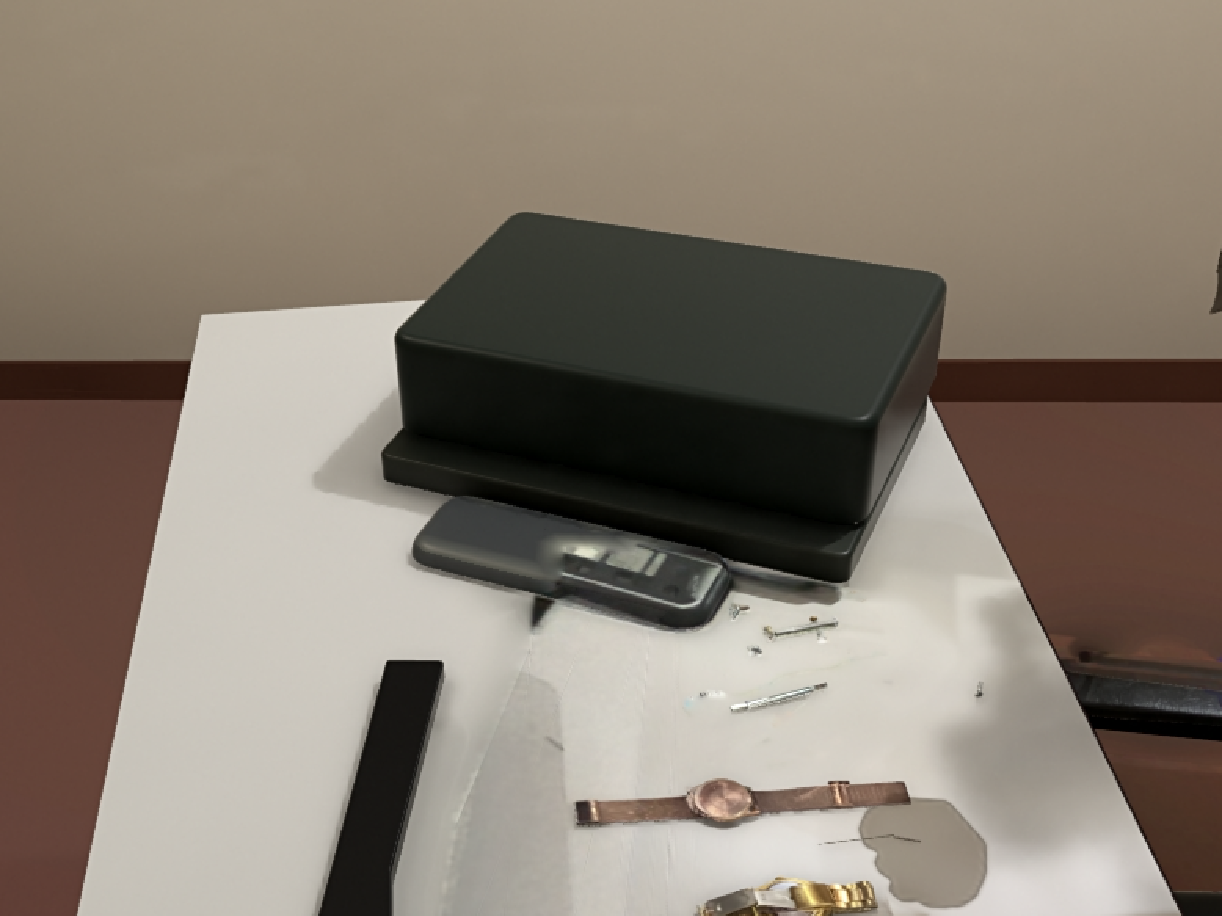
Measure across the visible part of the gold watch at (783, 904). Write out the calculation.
True span ≈ 10.5 cm
Endpoints: (704, 902), (871, 908)
Apparent span = √((871 - 704)² + (908 - 902)²) = 167 px
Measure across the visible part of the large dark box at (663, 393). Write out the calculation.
True span ≈ 44.5 cm
Endpoints: (395, 354), (918, 432)
Apparent span = √((918 - 395)² + (432 - 354)²) = 529 px
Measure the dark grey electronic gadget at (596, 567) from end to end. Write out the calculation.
True span ≈ 25.6 cm
Endpoints: (422, 527), (721, 596)
Apparent span = √((721 - 422)² + (596 - 527)²) = 307 px
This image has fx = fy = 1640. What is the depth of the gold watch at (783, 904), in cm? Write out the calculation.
Distance from the camera = focal length · true span / apparent span = 1640 · 10.5 / 167 = 103.1 cm
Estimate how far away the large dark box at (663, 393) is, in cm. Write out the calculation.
Distance from the camera = focal length · true span / apparent span = 1640 · 44.5 / 529 = 138.0 cm
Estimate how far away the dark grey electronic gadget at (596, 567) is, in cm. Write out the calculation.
Distance from the camera = focal length · true span / apparent span = 1640 · 25.6 / 307 = 136.8 cm
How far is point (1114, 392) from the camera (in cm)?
286.0
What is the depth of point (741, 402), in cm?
128.7
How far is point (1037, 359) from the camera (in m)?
2.85
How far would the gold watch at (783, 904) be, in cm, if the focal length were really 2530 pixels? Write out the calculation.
Distance from the camera = focal length · true span / apparent span = 2530 · 10.5 / 167 = 159.1 cm
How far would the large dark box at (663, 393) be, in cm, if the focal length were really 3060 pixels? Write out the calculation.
Distance from the camera = focal length · true span / apparent span = 3060 · 44.5 / 529 = 257.4 cm
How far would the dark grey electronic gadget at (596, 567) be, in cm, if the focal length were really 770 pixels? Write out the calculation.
Distance from the camera = focal length · true span / apparent span = 770 · 25.6 / 307 = 64.2 cm
